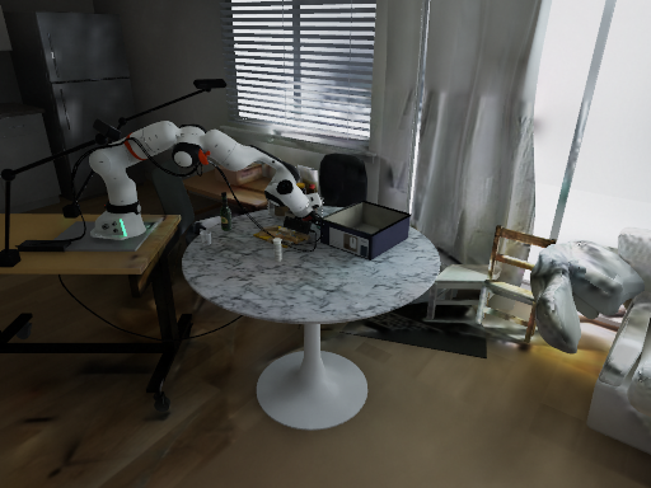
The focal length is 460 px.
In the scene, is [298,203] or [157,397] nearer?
[298,203]

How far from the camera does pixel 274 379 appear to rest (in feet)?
7.419

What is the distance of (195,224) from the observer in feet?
9.361

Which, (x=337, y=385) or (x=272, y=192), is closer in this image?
(x=272, y=192)

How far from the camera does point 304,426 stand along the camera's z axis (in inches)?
79.10

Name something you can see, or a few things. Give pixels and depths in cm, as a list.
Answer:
- open box (365, 239): 181.7 cm

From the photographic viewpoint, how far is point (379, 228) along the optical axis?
2.131m

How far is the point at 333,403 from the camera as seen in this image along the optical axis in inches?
83.27

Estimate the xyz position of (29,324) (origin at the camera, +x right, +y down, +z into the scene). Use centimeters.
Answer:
(-163.0, 44.5, 253.4)

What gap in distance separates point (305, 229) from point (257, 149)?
0.381m

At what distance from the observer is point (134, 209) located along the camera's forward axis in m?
1.948

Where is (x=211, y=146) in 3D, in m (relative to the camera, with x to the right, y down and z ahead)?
(-0.438, -0.375, 1.770)

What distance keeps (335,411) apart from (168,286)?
0.959 meters

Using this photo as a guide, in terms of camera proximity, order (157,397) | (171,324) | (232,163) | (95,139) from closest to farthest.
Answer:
(95,139)
(232,163)
(157,397)
(171,324)

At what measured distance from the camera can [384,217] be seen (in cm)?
209.4

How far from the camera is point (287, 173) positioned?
75.60 inches

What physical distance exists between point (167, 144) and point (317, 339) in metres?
1.052

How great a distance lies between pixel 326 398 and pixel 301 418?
15.0 centimetres
